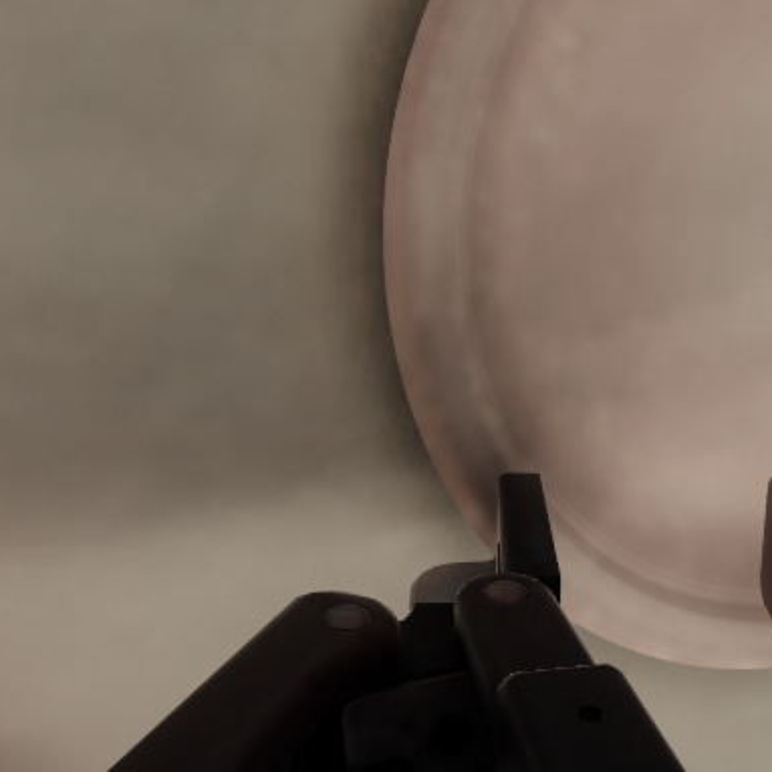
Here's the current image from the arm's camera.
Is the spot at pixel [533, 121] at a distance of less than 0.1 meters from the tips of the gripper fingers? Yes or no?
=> Yes
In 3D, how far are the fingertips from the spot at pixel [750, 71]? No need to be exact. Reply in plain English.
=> About 0.08 meters from the spot at pixel [750, 71].
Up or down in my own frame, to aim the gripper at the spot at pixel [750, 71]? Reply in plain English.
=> Move up.
